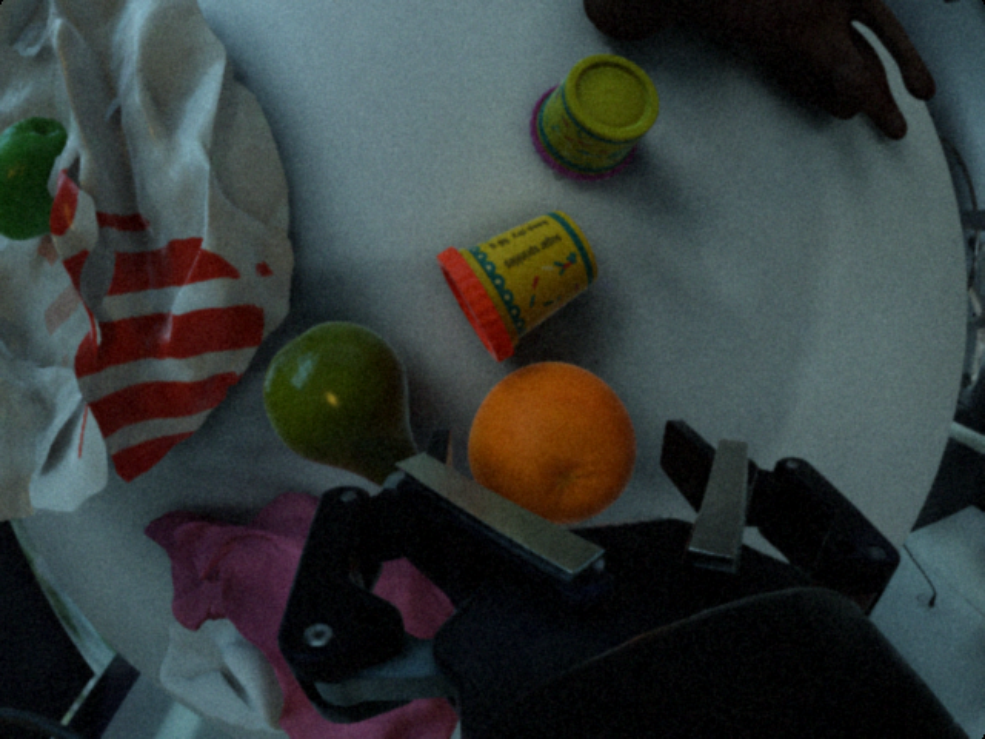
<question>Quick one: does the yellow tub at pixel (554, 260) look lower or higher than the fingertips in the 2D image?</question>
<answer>higher</answer>
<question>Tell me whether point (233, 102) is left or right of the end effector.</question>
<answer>left</answer>
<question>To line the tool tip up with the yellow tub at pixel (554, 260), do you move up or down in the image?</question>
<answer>up</answer>
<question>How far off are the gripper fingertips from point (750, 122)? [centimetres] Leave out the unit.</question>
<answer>20.5</answer>
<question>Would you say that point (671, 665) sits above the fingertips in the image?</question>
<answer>no</answer>
